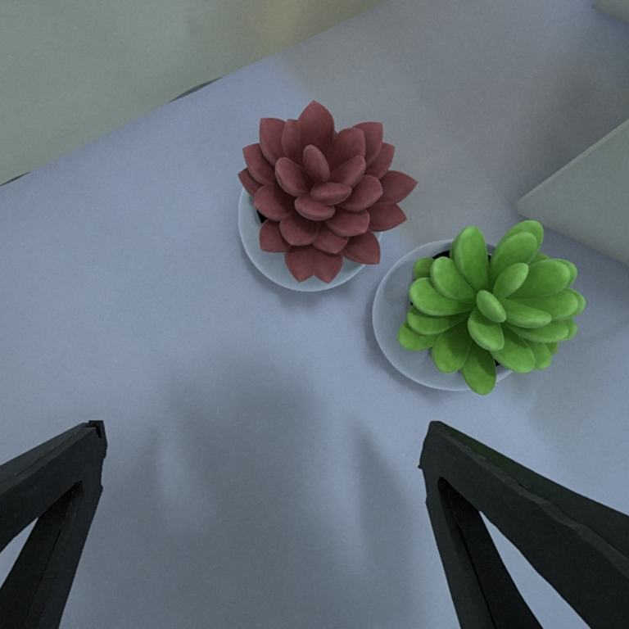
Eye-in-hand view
Looking through the camera, the green succulent at (463, 319) is about 5 inches away.
The red succulent at (291, 206) sits 5 inches from the camera.
